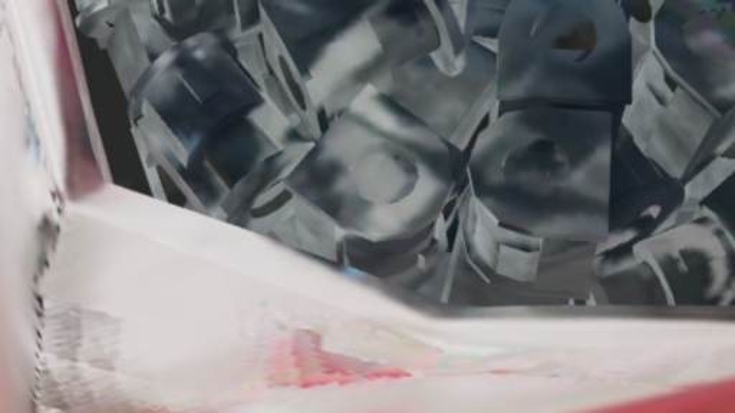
A gripper closing on the grey metal component at (553, 212) needs an opening of about 0.028 m.
The grey metal component at (553, 212) appears at a camera distance of 0.358 m.
